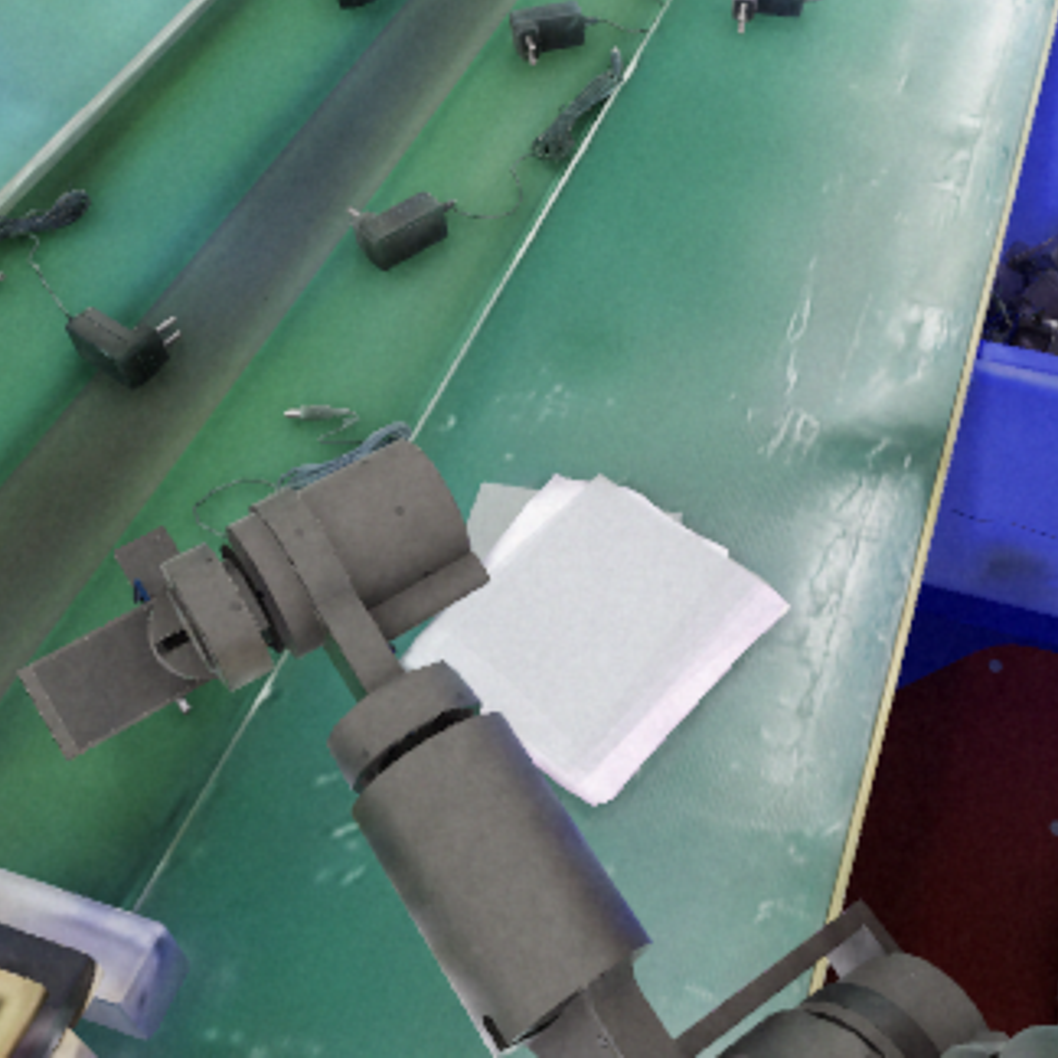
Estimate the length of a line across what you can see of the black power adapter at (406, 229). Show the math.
Physical span: about 6.8 cm
Edge pixels: (356, 240), (446, 222)
Span in the image = sqrt((446 - 356)^2 + (240 - 222)^2) = 92 px
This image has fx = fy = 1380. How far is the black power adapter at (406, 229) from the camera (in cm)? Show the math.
Distance from the camera = focal length * physical span / span in the image = 1380 * 6.8 / 92 = 102.0 cm
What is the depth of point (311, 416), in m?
0.92
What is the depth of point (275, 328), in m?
0.99
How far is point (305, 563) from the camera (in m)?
0.47
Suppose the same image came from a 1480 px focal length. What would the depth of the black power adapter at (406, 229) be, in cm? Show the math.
Distance from the camera = focal length * physical span / span in the image = 1480 * 6.8 / 92 = 109.4 cm
